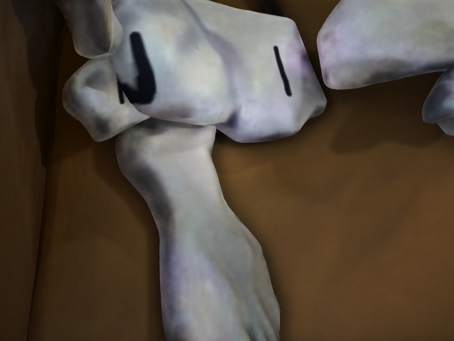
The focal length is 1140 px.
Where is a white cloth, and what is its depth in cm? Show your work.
Location: (191, 43)
Edges: (77, 70), (314, 72)
Span in the image = sqrt((314 - 77)^2 + (72 - 70)^2) = 237 px
Physical span ≈ 14.0 cm
Depth = focal length * physical span / span in the image = 1140 * 14.0 / 237 = 67.3 cm
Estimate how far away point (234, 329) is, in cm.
63.8
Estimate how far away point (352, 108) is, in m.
0.70
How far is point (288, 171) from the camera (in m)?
0.69
